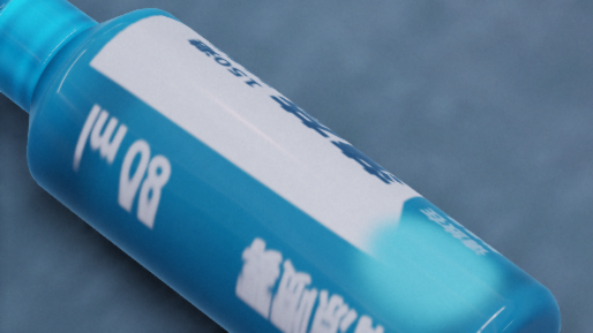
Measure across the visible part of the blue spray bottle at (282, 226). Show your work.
Actual size ≈ 4.3 cm
Edges: (214, 320), (345, 140)
Size in pixels = sqrt((345 - 214)^2 + (320 - 140)^2) = 223 px
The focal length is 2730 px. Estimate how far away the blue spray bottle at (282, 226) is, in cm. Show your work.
Distance = focal length * actual size / size in pixels = 2730 * 4.3 / 223 = 52.6 cm
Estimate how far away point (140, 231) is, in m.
0.531
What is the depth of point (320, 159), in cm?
52.5
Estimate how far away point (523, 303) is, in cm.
50.9
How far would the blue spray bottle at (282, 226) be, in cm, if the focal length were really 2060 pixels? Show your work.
Distance = focal length * actual size / size in pixels = 2060 * 4.3 / 223 = 39.7 cm
